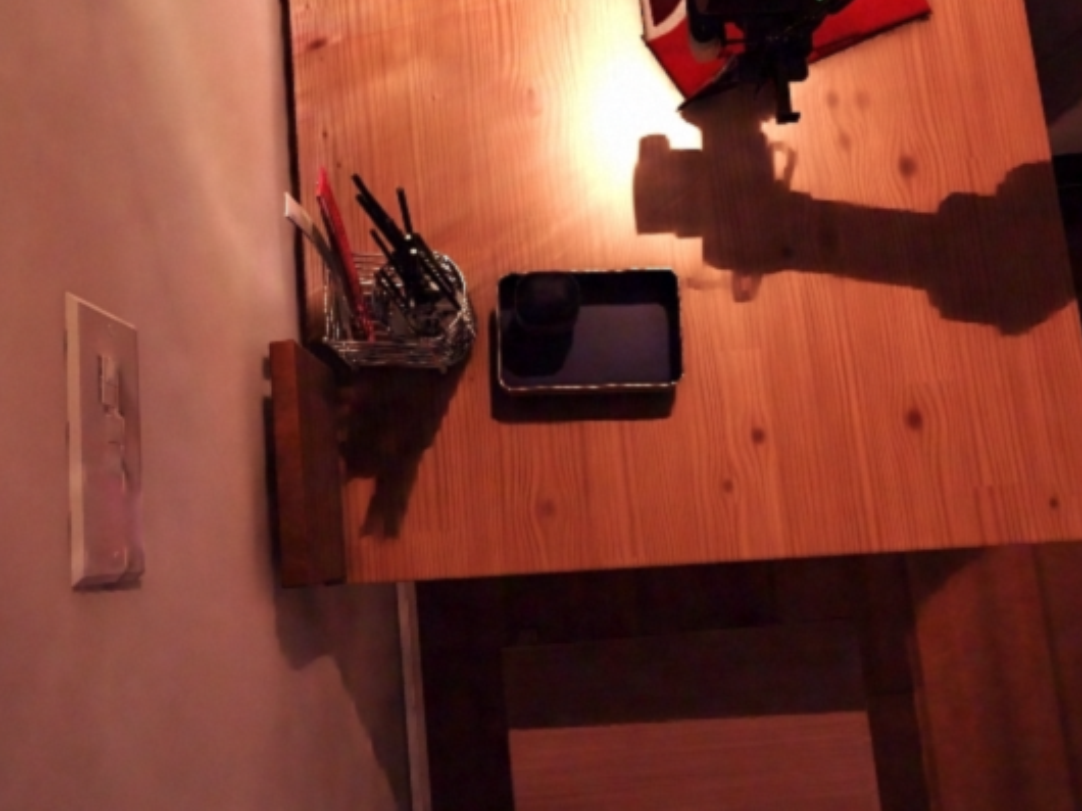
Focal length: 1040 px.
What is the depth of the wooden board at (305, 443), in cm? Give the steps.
True size ≈ 19.6 cm
Edges: (299, 345), (314, 584)
Size in pixels = √((314 - 299)² + (584 - 345)²) = 239 px
Distance from the camera = focal length × true size / size in pixels = 1040 × 19.6 / 239 = 85.3 cm
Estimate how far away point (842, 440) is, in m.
0.981
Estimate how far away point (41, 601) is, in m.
0.480
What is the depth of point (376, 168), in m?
1.044
